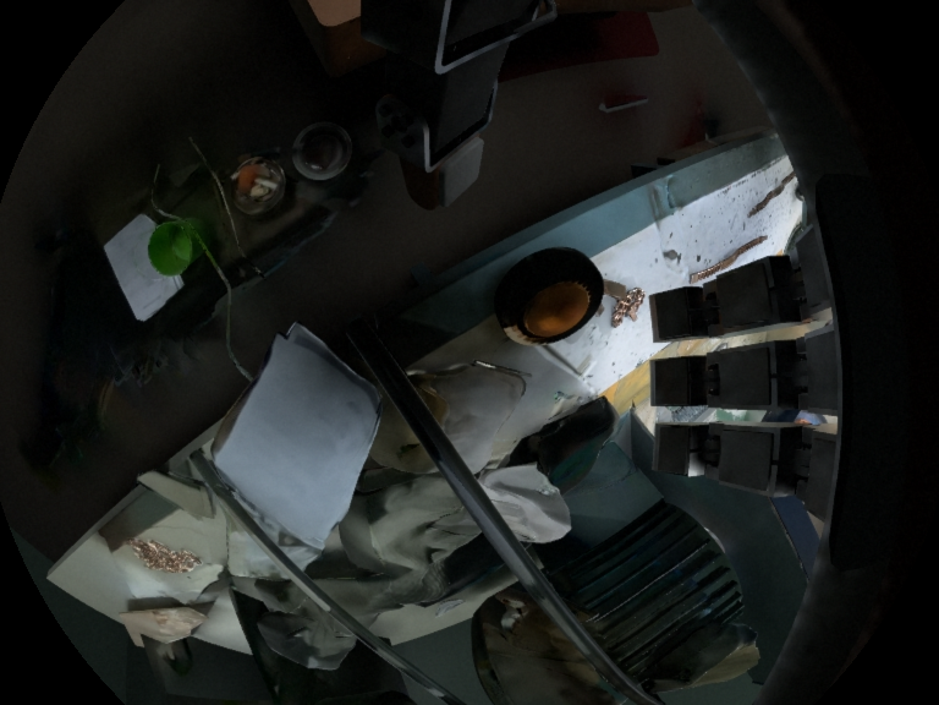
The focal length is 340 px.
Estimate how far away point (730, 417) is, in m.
0.564
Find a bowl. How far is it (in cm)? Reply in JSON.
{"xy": [331, 142], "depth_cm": 44.0}
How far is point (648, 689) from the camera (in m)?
0.165
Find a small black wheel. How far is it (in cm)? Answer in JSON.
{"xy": [548, 295], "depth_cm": 19.1}
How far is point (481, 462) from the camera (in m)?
0.224
